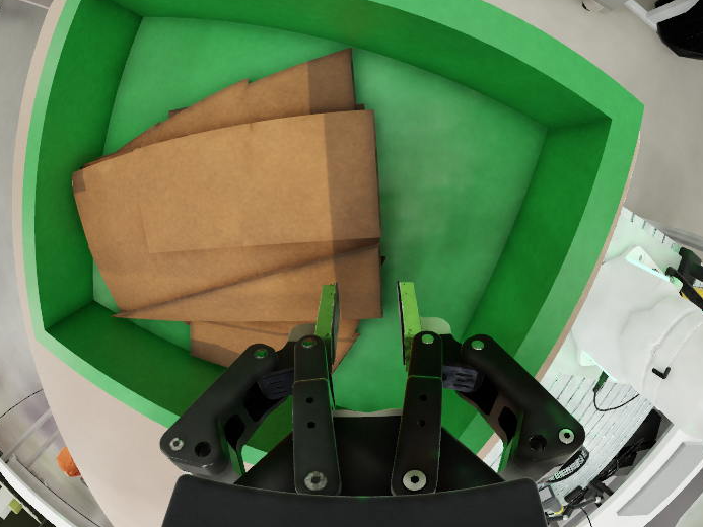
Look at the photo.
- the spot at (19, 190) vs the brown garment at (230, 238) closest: The brown garment at (230, 238).
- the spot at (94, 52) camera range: 13.8 cm.
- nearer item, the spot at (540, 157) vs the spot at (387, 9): The spot at (387, 9).
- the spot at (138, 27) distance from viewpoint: 16.4 cm.
